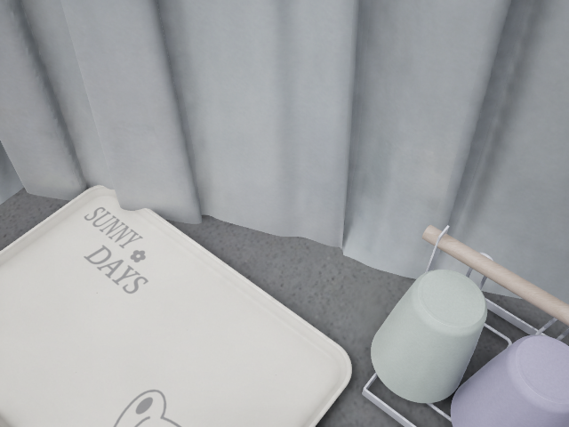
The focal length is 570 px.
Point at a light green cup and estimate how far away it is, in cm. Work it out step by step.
Position in the image: (428, 367)
Opposite edges: (393, 309), (470, 361)
Span in pixels = √((470 − 393)² + (361 − 309)²) = 93 px
True span ≈ 7.3 cm
Distance from the camera = focal length × true span / span in pixels = 570 × 7.3 / 93 = 44.7 cm
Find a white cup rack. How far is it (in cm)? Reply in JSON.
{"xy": [561, 307], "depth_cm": 41.9}
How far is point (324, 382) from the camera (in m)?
0.546
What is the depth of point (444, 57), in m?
0.451
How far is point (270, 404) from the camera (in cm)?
53.3
